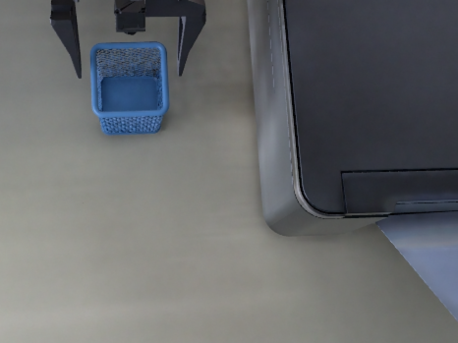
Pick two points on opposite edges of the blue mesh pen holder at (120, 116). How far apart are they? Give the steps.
Actual span ≈ 7.8 cm
Edges: (91, 89), (168, 86)
Apparent span = sqrt((168 - 91)^2 + (89 - 86)^2) = 77 px
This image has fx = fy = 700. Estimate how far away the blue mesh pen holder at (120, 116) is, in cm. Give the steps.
Distance = focal length * actual span / apparent span = 700 * 7.8 / 77 = 70.9 cm
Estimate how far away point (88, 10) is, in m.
0.820
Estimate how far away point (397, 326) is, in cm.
79.5
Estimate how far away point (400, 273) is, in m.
0.803
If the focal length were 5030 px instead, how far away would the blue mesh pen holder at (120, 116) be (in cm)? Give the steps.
Distance = focal length * actual span / apparent span = 5030 * 7.8 / 77 = 509.5 cm
